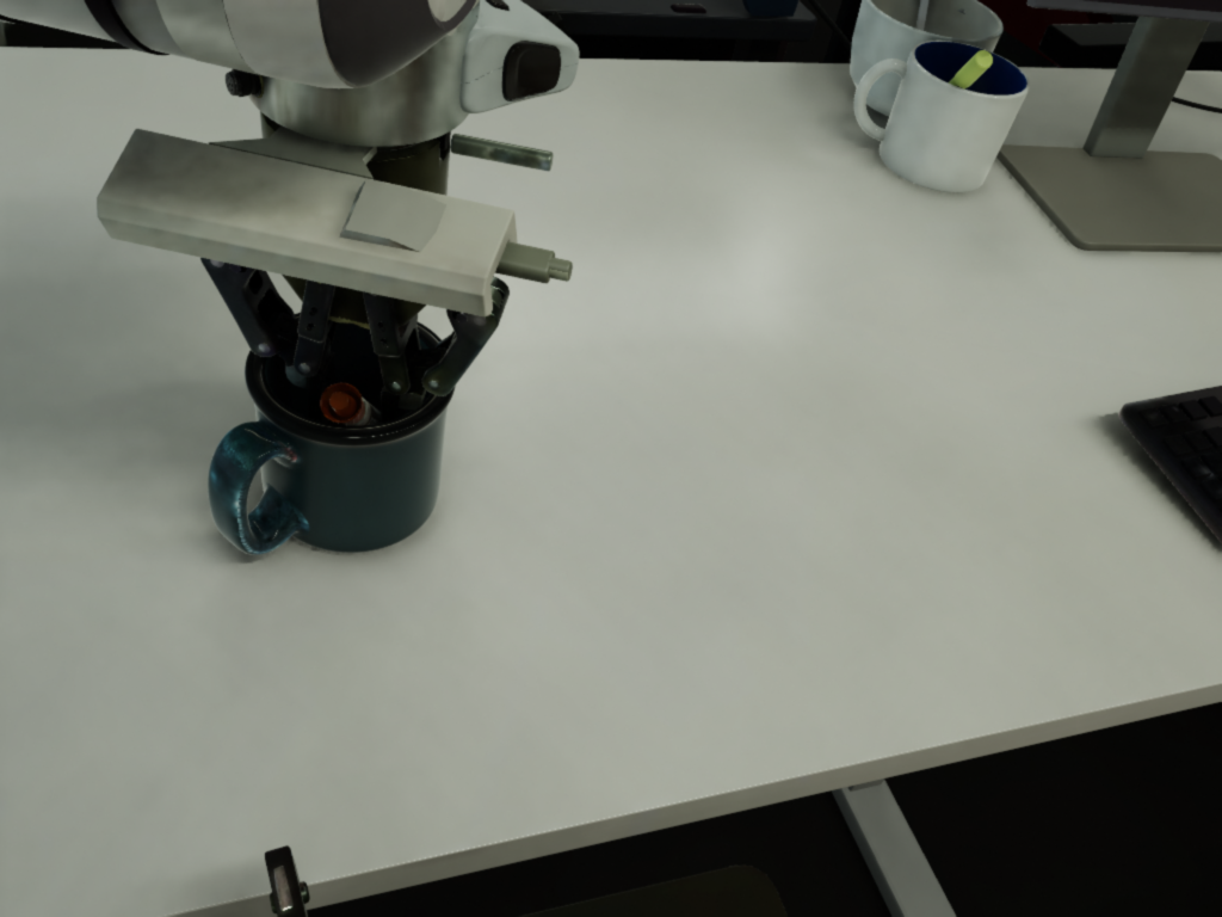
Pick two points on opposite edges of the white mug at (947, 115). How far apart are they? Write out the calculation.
Actual span ≈ 13.5 cm
Edges: (865, 74), (1003, 143)
Span in pixels = √((1003 − 865)² + (143 − 74)²) = 154 px
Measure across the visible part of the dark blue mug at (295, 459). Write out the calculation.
Actual span ≈ 11.9 cm
Edges: (217, 445), (440, 486)
Span in pixels = √((440 − 217)² + (486 − 445)²) = 227 px
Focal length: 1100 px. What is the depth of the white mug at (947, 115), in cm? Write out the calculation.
Distance = focal length × actual span ÷ span in pixels = 1100 × 13.5 ÷ 154 = 96.4 cm
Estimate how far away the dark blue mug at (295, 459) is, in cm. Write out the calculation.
Distance = focal length × actual span ÷ span in pixels = 1100 × 11.9 ÷ 227 = 57.7 cm
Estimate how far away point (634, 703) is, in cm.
54.6
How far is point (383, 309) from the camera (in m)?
0.49
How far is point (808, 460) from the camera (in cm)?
69.7
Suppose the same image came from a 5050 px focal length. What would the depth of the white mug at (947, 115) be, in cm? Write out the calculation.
Distance = focal length × actual span ÷ span in pixels = 5050 × 13.5 ÷ 154 = 442.7 cm
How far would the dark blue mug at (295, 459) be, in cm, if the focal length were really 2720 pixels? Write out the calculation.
Distance = focal length × actual span ÷ span in pixels = 2720 × 11.9 ÷ 227 = 142.6 cm
